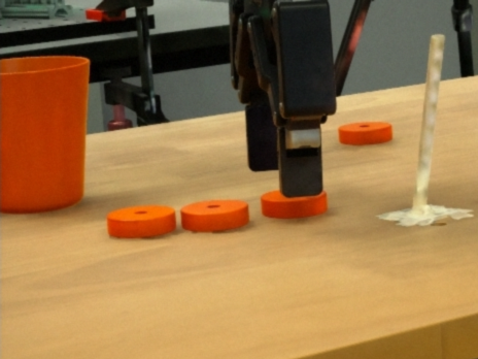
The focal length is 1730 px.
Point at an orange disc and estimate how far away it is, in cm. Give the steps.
Location: (362, 132)
Edges: (339, 133), (392, 133)
Apparent span = 392 - 339 = 53 px
Physical span ≈ 3.6 cm
Depth = focal length × physical span / apparent span = 1730 × 3.6 / 53 = 117.5 cm
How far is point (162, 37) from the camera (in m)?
1.427
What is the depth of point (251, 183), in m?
1.055
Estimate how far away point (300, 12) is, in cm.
86.9
